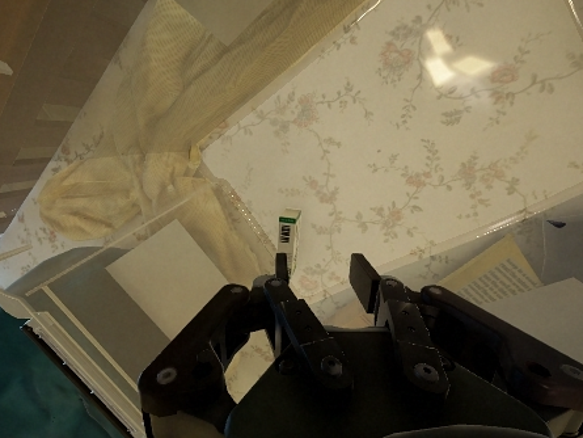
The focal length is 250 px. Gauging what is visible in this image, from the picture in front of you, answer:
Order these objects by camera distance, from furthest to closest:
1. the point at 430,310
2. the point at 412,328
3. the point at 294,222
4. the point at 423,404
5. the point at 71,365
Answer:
the point at 294,222
the point at 71,365
the point at 430,310
the point at 412,328
the point at 423,404

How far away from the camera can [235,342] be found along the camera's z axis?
112mm

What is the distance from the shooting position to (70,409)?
0.238 metres

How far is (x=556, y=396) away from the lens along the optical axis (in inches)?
2.92

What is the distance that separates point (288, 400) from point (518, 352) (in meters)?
0.078

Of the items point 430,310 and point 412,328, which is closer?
point 412,328

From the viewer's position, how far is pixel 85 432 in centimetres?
23.9

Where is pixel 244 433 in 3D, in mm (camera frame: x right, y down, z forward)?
(-12, 52, 58)

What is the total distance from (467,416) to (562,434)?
0.042 metres

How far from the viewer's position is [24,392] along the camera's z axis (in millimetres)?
224

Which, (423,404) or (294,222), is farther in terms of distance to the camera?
(294,222)

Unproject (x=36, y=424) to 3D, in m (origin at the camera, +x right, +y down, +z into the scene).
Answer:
(-0.256, 0.207, 0.233)

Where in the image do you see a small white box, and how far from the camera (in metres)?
[294, 220], 0.338 metres

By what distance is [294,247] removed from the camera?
35.3cm

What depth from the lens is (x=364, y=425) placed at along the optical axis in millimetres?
62

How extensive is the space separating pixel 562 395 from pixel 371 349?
52mm

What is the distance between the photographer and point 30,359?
21.4 centimetres

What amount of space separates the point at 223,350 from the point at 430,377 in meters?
0.071
